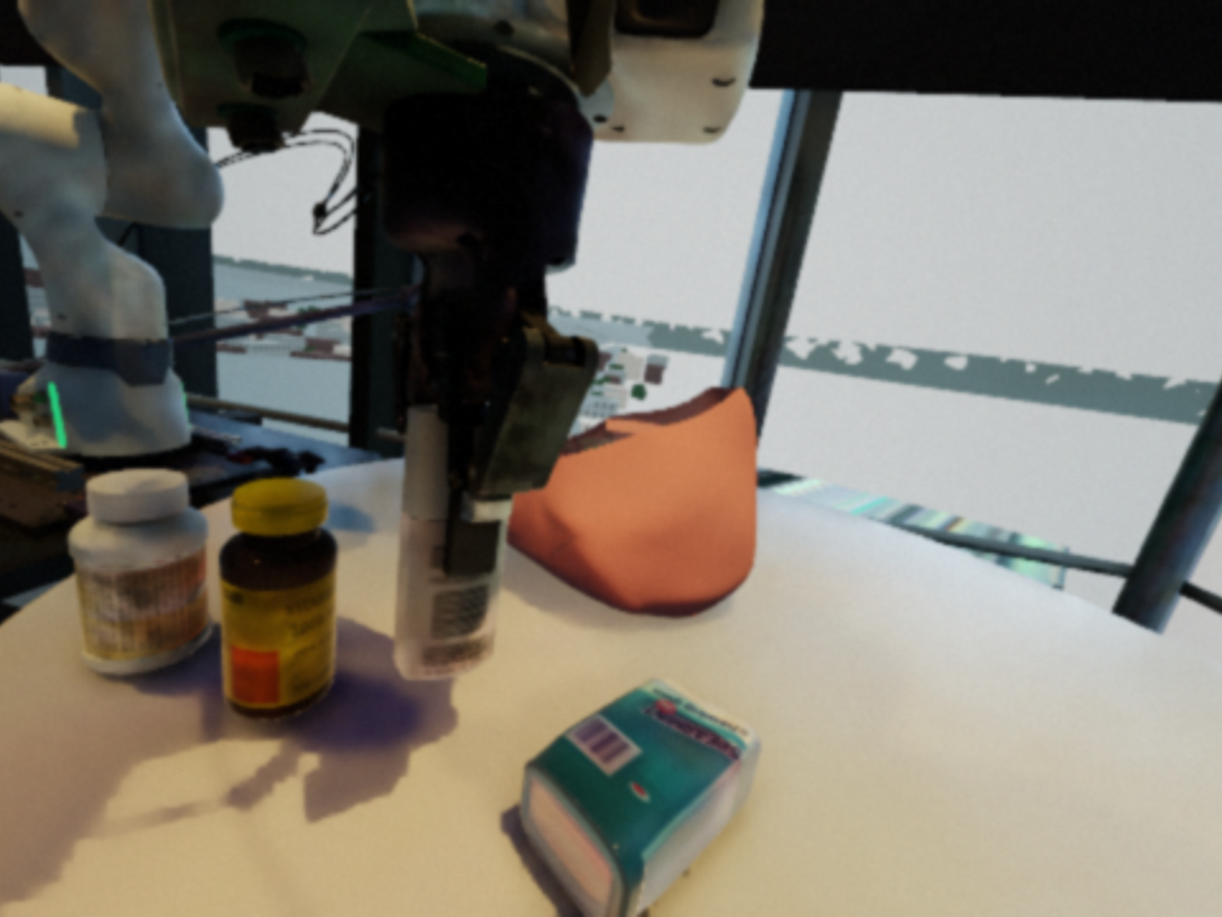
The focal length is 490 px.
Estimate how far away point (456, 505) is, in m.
0.19
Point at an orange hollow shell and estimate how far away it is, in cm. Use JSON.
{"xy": [653, 518], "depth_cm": 33.1}
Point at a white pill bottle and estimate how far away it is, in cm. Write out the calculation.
Position in the image: (148, 564)
Edge pixels: (137, 522), (149, 669)
Apparent span = √((149 − 137)² + (669 − 522)²) = 147 px
True span ≈ 7.6 cm
Depth = focal length × true span ÷ apparent span = 490 × 7.6 ÷ 147 = 25.3 cm
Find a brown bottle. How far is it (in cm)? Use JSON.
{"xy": [299, 655], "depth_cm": 22.8}
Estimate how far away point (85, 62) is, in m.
0.48
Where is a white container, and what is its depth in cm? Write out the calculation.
Position in the image: (434, 607)
Edge pixels: (397, 593), (498, 603)
Apparent span = √((498 − 397)² + (603 − 593)²) = 101 px
True span ≈ 4.5 cm
Depth = focal length × true span ÷ apparent span = 490 × 4.5 ÷ 101 = 21.8 cm
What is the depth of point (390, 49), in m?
0.13
